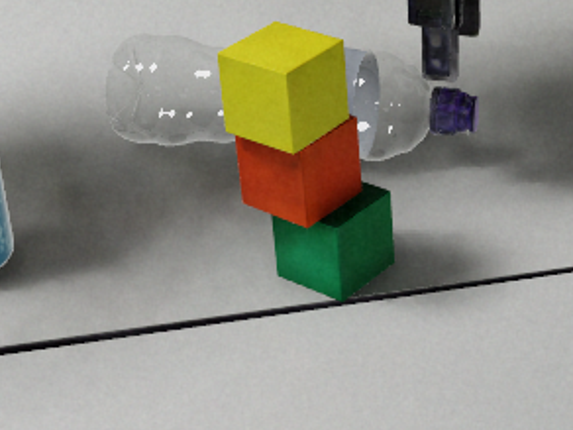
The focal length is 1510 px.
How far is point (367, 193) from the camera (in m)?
0.87
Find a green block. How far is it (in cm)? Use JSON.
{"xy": [352, 258], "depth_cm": 86.0}
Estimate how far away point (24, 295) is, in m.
0.88
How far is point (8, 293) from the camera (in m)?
0.88
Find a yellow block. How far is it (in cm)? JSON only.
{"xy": [260, 101], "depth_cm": 81.1}
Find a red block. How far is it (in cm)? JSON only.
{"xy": [334, 163], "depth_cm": 84.6}
